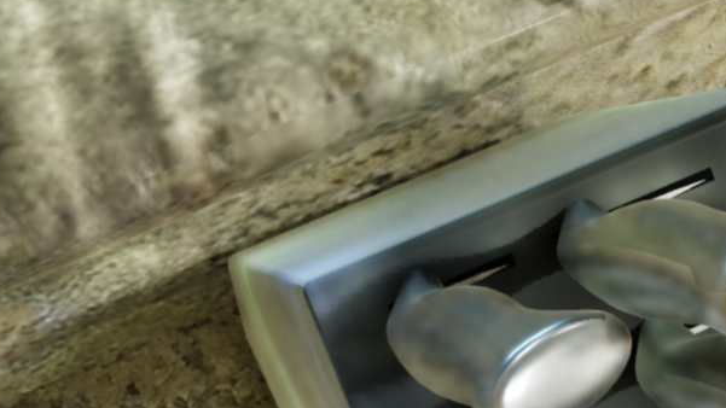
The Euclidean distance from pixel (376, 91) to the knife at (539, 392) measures 28.7 cm.
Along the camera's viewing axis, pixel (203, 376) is 62.6 cm out.
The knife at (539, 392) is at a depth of 27.5 cm.
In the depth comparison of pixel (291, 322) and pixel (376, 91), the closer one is pixel (291, 322).
